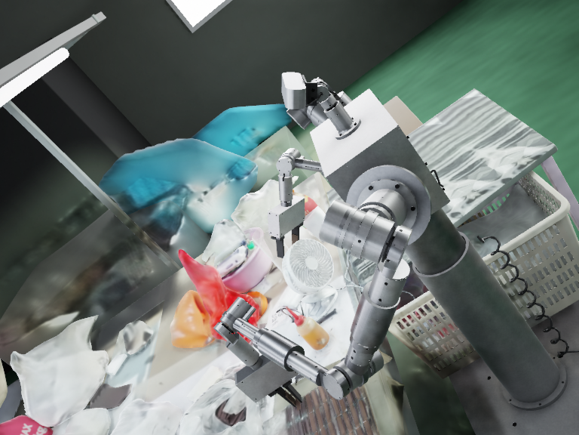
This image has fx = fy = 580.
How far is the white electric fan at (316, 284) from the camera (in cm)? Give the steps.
Physical size ≈ 23.4 cm
Endpoints: (294, 243), (330, 309)
Size in the image = √((330 - 294)² + (309 - 243)²) = 75 px
Distance = focal length × physical size / size in the image = 580 × 23.4 / 75 = 181.0 cm
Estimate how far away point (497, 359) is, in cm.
154.8
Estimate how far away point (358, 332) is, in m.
1.064
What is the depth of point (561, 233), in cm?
158.8
